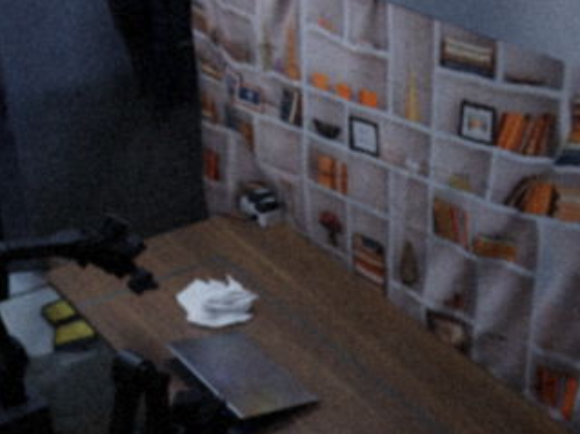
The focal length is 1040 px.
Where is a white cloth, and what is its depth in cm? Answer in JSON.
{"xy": [200, 304], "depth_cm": 290.4}
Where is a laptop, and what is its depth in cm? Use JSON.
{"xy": [244, 373], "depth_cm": 263.8}
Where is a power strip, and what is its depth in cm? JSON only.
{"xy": [259, 202], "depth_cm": 332.0}
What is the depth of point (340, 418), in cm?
258.4
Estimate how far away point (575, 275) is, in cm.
247.0
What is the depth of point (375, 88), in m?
2.764
